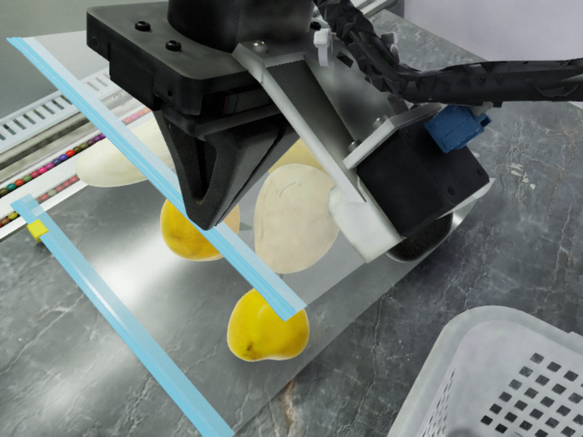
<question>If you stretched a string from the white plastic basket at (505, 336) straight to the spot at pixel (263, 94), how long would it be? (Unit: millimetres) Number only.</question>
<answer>222</answer>
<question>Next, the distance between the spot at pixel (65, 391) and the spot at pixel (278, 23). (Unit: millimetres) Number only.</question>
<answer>308</answer>
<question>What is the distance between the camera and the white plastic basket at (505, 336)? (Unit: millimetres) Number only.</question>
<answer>331</answer>
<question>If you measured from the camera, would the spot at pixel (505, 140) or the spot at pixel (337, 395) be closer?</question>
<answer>spot at pixel (337, 395)</answer>
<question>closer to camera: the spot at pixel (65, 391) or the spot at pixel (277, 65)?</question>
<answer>spot at pixel (277, 65)</answer>
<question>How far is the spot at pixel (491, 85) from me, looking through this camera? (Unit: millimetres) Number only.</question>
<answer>148</answer>
